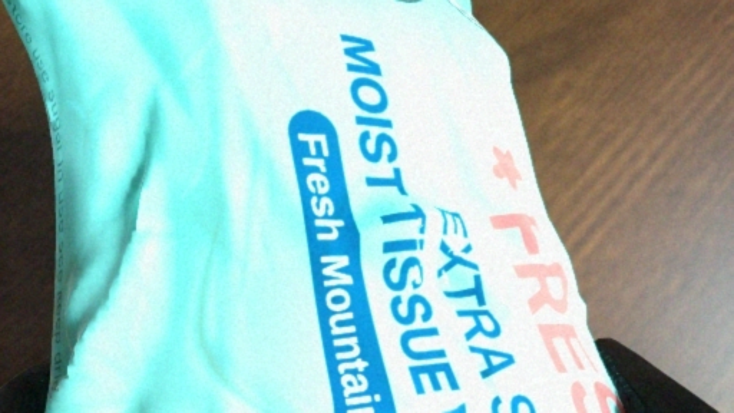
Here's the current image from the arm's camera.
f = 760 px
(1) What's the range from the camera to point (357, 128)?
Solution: I'd estimate 8.1 centimeters.
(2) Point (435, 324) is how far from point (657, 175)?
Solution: approx 10.3 centimeters
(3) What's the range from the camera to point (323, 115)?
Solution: Close to 8.1 centimeters.
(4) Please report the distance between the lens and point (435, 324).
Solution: Looks like 7.2 centimeters.
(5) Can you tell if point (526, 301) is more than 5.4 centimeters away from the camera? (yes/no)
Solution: Yes
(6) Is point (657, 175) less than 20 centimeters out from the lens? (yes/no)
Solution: Yes
